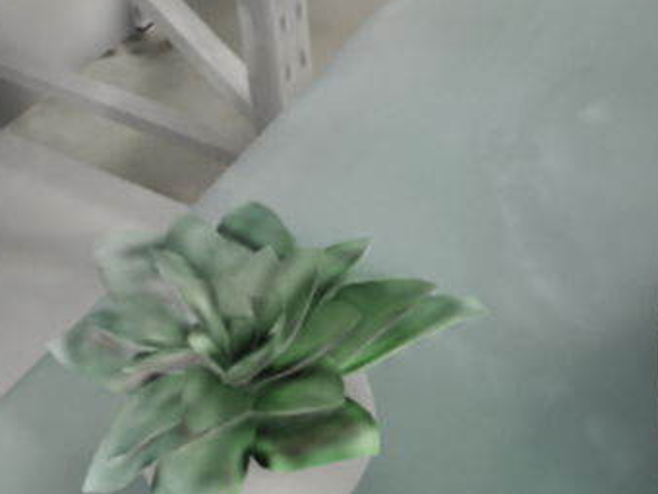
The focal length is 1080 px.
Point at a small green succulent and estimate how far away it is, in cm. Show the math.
Pixel: (275, 324)
Endpoints: (108, 294), (379, 453)
Apparent size = sqrt((379 - 108)**2 + (453 - 294)**2) = 314 px
True size ~ 8.0 cm
Depth = focal length * true size / apparent size = 1080 * 8.0 / 314 = 27.5 cm
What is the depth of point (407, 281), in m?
0.27
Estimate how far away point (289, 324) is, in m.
0.27
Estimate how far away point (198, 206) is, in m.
0.41
